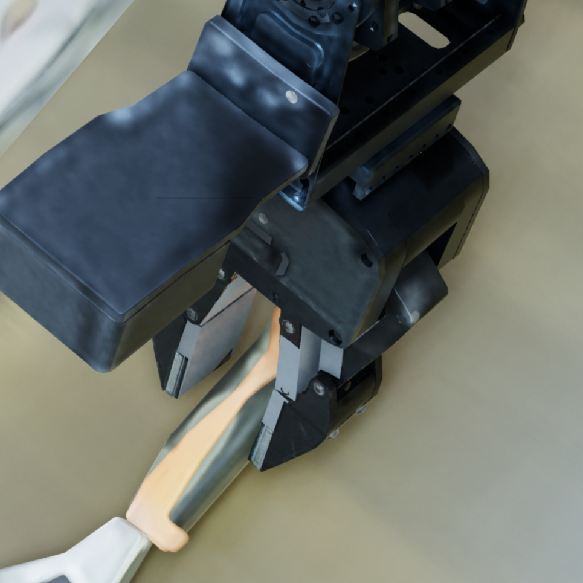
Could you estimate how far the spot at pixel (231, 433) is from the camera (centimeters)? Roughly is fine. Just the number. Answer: 86
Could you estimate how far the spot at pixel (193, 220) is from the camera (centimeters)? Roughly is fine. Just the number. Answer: 69
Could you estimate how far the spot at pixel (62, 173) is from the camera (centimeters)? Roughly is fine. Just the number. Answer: 69
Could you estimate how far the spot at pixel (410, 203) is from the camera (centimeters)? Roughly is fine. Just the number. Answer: 76
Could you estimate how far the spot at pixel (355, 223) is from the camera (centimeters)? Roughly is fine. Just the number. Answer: 75
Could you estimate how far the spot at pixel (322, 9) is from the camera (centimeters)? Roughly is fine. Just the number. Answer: 68
